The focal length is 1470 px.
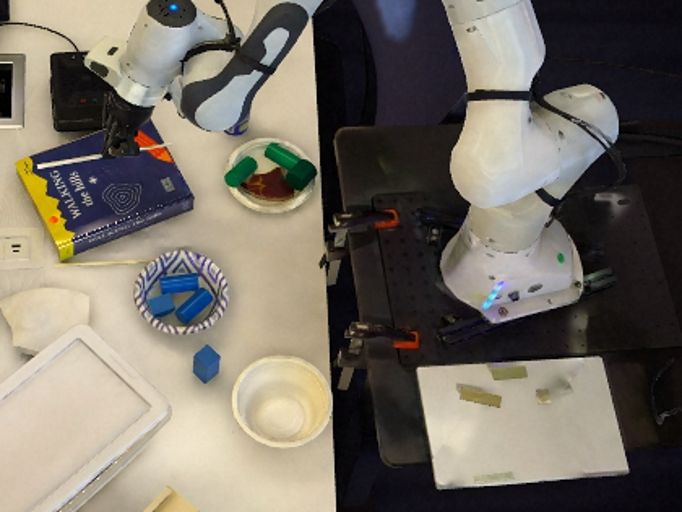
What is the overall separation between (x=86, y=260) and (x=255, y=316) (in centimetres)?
29.0

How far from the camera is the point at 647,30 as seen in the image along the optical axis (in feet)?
12.510

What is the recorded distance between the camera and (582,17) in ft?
12.490

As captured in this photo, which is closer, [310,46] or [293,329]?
[293,329]

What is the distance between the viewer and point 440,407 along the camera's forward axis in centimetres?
217.0

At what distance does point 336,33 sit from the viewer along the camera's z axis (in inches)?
144.66

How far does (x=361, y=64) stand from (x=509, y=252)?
62.89 inches

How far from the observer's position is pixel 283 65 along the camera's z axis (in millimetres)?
2655

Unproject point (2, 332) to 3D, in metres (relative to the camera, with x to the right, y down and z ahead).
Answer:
(-0.532, 0.120, 2.317)

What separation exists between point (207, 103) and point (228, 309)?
413 mm

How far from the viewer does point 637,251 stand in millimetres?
2356

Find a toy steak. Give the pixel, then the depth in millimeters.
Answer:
[280, 192], 2500 millimeters

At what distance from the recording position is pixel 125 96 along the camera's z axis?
2.212 metres

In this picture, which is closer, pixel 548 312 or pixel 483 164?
pixel 483 164

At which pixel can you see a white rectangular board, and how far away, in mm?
(499, 442), 2152 mm

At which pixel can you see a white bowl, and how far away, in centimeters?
(275,407), 230.3 centimeters

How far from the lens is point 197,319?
2367mm

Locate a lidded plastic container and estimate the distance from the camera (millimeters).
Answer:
(43,451), 2099 millimeters

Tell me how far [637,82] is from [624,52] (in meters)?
0.095

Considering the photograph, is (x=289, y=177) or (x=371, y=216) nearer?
(x=371, y=216)

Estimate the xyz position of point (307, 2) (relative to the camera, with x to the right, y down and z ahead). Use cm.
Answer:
(-4.6, -35.2, 203.4)
